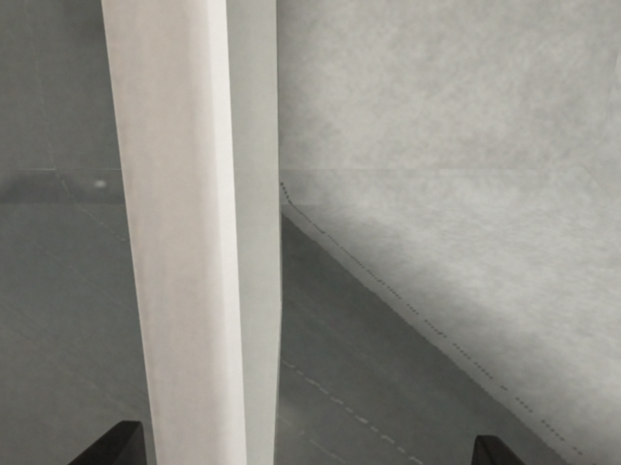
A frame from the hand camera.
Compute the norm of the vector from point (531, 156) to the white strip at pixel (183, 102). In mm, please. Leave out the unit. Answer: 449
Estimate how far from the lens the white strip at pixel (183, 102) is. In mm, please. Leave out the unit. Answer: 55
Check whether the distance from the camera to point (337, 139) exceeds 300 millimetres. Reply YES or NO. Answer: YES.
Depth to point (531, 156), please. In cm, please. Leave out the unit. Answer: 47.7
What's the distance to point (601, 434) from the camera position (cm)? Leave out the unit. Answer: 29.8
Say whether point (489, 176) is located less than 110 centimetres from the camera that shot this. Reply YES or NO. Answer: YES.
